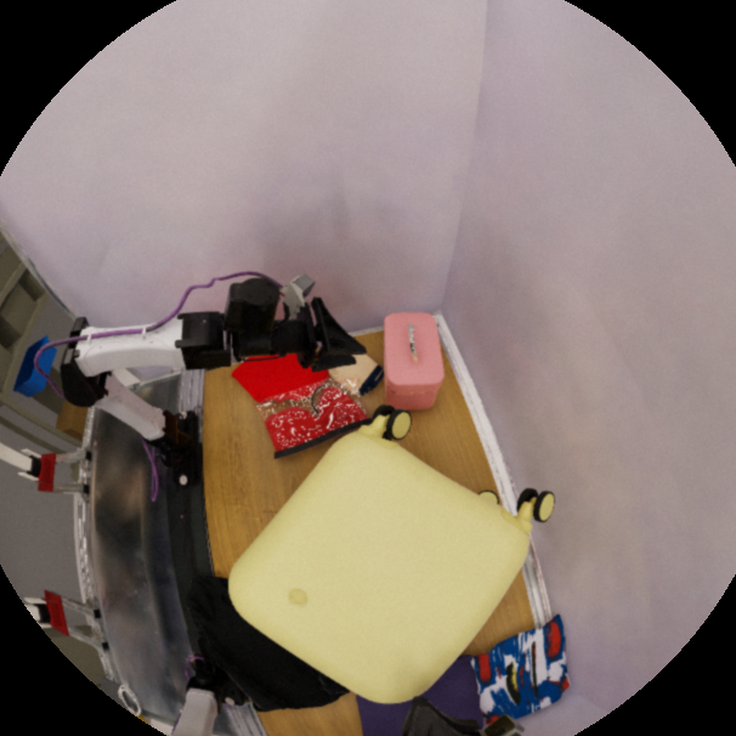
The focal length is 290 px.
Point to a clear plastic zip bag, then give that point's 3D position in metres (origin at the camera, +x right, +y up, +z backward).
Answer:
(304, 425), at (-0.149, -0.134, -0.653)

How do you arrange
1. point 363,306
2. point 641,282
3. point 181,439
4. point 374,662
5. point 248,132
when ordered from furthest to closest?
point 363,306 → point 181,439 → point 248,132 → point 374,662 → point 641,282

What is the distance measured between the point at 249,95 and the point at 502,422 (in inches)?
32.88

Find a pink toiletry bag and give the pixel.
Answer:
(418, 369)

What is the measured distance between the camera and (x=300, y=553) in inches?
13.25

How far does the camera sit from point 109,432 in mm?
672

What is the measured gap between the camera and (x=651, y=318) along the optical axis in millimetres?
215

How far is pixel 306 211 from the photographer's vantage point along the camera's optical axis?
0.513m

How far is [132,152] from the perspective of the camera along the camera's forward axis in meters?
0.283

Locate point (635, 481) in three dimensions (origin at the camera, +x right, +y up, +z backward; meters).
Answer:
(0.374, -0.158, -0.255)

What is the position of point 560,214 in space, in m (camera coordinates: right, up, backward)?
(0.280, 0.225, -0.313)

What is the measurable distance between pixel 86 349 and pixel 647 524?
825mm

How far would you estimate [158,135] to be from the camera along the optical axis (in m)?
0.281

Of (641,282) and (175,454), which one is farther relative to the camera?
(175,454)

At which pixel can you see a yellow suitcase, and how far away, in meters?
[403, 584], 0.312 meters

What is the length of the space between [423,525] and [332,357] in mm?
312

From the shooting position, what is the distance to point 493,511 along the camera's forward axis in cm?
36.4

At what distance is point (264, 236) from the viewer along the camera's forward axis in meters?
0.536

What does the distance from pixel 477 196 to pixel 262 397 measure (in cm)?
69.7

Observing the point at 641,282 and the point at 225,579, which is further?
the point at 225,579
